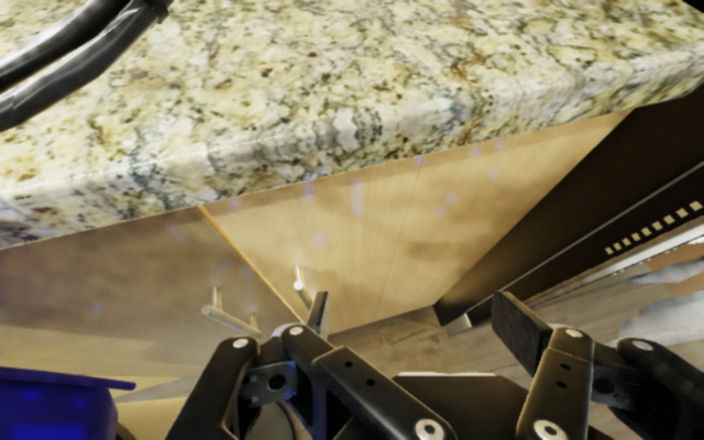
Tell me the distance between the camera and the spot at 153,332. In metres, please. Just the number. 0.423
distance camera the spot at 272,386
In metres, please. Just the number. 0.098
How far is the spot at 567,177 from where the picture was taken (metres)? Just the number. 0.359
distance from camera to the spot at 493,230 (metres)? Just the number. 0.443
Give an estimate of the distance between the spot at 278,243 and the spot at 153,332. In metres, please. Just the number. 0.289
Could you estimate how far the spot at 278,243 is from the camera (metres)? Just the number. 0.294
